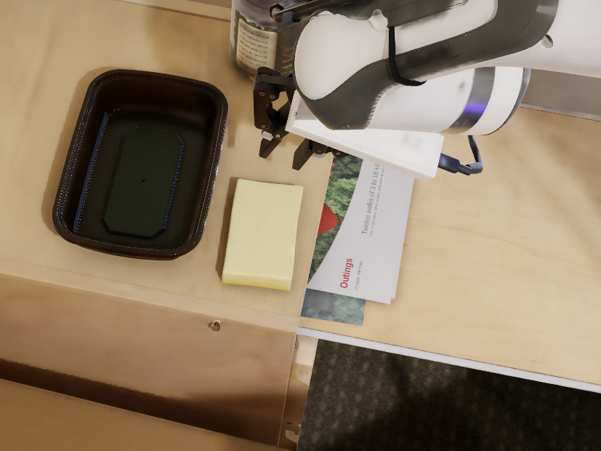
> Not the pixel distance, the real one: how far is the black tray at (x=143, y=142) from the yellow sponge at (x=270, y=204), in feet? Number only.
0.5
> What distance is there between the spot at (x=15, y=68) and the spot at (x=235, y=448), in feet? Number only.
1.6
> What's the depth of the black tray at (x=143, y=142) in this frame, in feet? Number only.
4.5
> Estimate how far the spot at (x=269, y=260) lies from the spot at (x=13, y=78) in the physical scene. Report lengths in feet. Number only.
1.2
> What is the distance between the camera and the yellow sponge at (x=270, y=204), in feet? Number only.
4.3
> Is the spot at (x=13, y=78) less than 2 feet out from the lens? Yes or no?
No
